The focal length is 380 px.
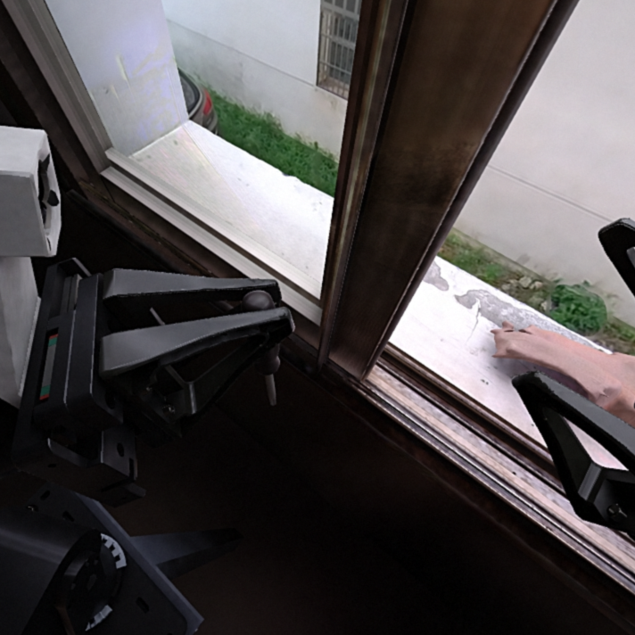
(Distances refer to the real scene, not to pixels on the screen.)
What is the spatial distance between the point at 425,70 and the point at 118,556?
43.8cm

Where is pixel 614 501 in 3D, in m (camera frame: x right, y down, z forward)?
(0.122, 0.076, 0.170)

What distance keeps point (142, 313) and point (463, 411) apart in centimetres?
36.3

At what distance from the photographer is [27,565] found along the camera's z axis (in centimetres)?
24.1

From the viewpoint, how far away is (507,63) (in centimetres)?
12.7

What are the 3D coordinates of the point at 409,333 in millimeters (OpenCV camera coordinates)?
(116, 19, 500)

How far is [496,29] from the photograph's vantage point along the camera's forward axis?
0.122 meters

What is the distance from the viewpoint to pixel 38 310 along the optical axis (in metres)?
0.155

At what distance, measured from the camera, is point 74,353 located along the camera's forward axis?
13.6cm

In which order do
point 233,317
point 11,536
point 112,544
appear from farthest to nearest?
point 112,544
point 11,536
point 233,317

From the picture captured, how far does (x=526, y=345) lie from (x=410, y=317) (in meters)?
0.134

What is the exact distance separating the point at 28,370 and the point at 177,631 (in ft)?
1.064

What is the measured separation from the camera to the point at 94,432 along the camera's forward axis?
0.137 metres

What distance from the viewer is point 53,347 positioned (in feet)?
0.463

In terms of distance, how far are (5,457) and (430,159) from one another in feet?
0.707

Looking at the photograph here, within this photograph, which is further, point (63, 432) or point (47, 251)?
point (63, 432)

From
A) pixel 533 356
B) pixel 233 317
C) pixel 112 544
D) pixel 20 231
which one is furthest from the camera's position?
pixel 533 356

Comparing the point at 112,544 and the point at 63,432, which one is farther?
the point at 112,544

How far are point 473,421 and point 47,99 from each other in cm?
57.1

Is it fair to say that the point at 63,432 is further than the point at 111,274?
No

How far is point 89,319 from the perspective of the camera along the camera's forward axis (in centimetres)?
14.6

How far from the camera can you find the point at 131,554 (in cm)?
36.8

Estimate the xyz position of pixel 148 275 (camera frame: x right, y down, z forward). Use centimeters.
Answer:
(-7.7, -1.9, 16.7)
